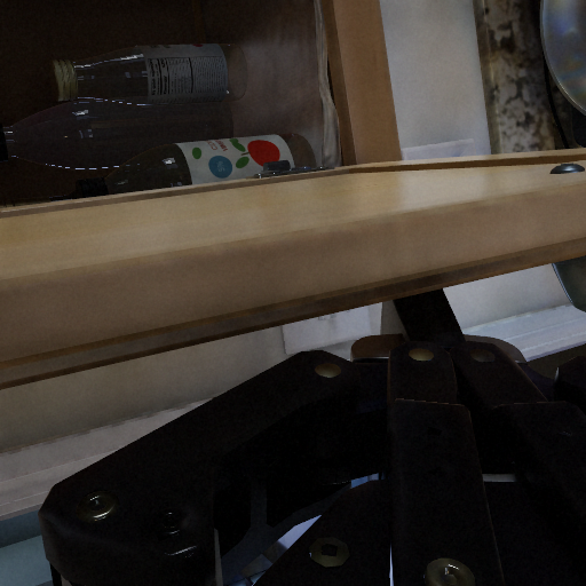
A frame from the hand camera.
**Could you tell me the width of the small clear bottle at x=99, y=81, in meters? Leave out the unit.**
0.05

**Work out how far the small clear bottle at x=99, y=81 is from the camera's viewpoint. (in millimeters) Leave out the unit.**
597

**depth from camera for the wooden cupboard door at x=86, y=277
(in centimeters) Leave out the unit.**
11

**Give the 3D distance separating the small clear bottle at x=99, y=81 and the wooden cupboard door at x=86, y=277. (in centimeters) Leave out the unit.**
54

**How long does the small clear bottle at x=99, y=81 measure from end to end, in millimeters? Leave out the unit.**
154

